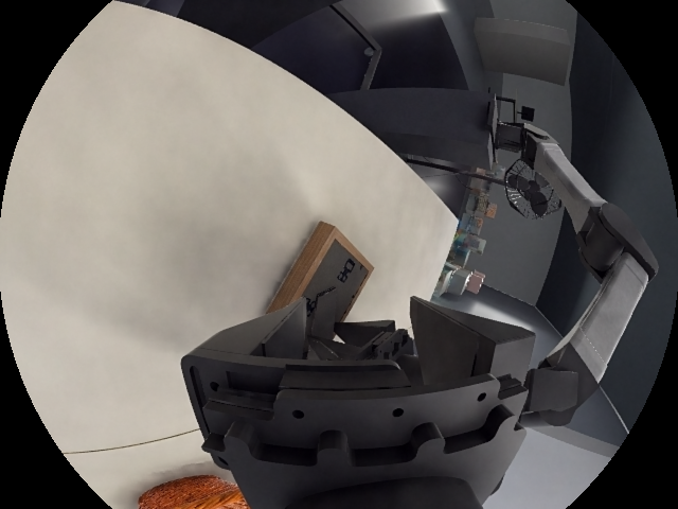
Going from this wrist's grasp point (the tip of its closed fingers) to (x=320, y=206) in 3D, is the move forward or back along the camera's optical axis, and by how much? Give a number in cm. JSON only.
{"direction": "forward", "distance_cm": 11.1}

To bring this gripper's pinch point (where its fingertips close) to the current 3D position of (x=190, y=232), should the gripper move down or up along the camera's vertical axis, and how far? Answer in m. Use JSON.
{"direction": "up", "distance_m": 0.047}

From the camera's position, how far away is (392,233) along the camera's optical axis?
39.7 cm

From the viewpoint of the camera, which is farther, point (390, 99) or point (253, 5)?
point (390, 99)

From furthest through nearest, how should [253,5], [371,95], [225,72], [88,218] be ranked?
1. [371,95]
2. [253,5]
3. [225,72]
4. [88,218]

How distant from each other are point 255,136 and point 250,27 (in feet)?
0.750

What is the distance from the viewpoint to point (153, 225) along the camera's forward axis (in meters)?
0.126

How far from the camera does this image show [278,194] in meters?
0.201

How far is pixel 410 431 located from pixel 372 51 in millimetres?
1629

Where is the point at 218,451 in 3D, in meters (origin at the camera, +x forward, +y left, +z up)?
(0.034, 0.026, -0.043)

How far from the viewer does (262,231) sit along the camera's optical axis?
20.2 cm

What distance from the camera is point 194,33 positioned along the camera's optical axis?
0.285ft

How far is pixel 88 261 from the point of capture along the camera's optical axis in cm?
9.2

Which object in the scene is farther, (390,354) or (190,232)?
(390,354)

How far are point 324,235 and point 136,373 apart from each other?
9.02 inches

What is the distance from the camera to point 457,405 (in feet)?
0.128

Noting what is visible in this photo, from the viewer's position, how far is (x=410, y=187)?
15.44 inches

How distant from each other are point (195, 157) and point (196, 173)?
12 mm

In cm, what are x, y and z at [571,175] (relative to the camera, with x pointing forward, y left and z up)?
(24.0, -39.2, 13.3)

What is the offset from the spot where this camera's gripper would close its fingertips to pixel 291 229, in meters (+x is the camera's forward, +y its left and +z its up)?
(0.093, 0.058, 0.056)

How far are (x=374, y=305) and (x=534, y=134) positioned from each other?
1.626 feet

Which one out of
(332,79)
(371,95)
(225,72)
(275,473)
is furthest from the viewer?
(332,79)

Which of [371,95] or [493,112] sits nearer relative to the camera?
[493,112]

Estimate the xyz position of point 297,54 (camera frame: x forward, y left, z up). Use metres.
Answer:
(0.817, 0.198, 0.946)

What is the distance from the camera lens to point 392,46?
122.3 cm

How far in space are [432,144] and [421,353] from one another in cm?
51.8

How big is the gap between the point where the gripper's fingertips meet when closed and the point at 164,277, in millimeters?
145
